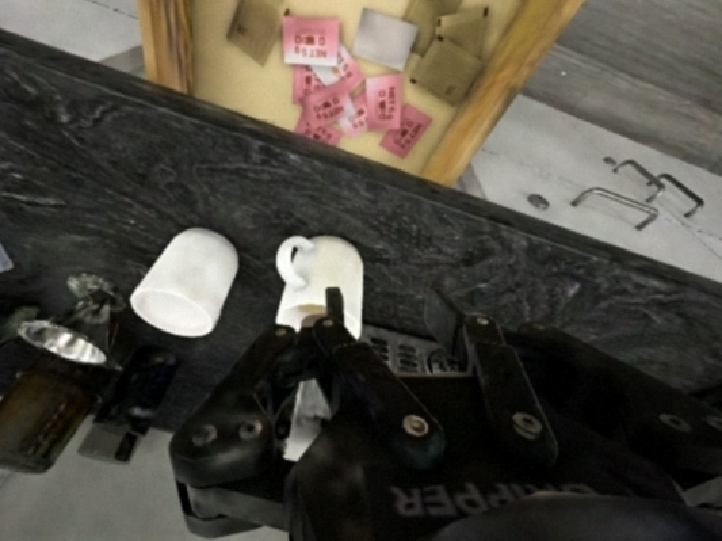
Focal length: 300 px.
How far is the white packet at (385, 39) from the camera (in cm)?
30.5
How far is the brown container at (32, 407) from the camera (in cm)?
40.1
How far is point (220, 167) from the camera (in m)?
0.266
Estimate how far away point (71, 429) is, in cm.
42.6
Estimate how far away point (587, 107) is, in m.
0.935
